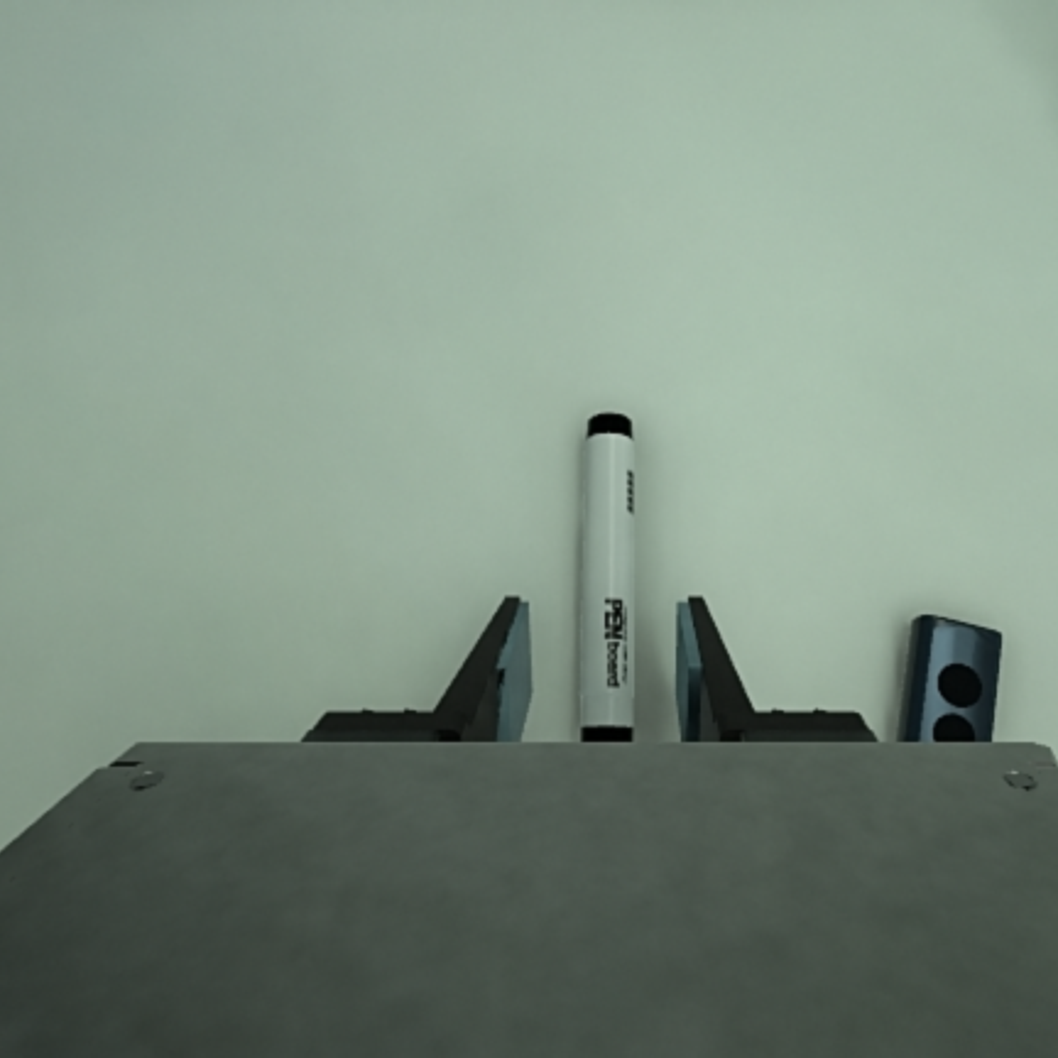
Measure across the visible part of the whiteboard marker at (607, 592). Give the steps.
Real size ≈ 10.0 cm
Endpoints: (607, 411), (607, 724)
Size in the image = 724 − 411 = 313 px
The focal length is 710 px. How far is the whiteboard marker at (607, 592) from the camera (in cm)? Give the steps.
Distance = focal length × real size / size in the image = 710 × 10.0 / 313 = 22.7 cm
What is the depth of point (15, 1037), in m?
0.069
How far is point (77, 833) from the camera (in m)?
0.096
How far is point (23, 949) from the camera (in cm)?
7.8
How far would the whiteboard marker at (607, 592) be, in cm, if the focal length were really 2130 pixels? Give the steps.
Distance = focal length × real size / size in the image = 2130 × 10.0 / 313 = 68.1 cm
